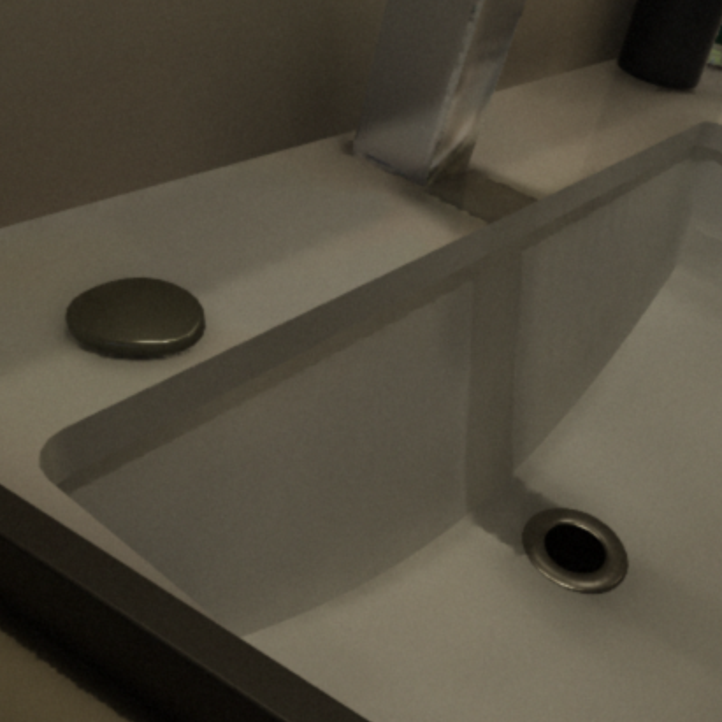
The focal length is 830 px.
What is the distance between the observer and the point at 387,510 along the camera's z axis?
15.53 inches

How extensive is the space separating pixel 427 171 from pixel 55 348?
199mm

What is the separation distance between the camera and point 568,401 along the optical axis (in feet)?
1.744

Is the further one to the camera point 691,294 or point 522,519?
point 691,294

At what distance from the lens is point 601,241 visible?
502mm

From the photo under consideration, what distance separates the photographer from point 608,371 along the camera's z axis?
21.83 inches

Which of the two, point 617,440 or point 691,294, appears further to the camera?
point 691,294

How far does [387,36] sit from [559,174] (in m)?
0.122

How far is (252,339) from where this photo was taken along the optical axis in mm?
280

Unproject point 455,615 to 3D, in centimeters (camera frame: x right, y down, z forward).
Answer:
(4.6, 12.3, 39.1)

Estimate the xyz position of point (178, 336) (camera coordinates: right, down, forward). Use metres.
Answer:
(-0.056, -0.007, 0.266)

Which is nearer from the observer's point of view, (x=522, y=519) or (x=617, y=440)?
(x=522, y=519)

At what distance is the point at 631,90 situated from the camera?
59.3 cm

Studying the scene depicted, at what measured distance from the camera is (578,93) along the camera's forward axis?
563 millimetres

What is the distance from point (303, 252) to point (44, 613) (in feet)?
0.619

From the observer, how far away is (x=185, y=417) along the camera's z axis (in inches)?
10.91

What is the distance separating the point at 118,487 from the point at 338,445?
4.17 inches
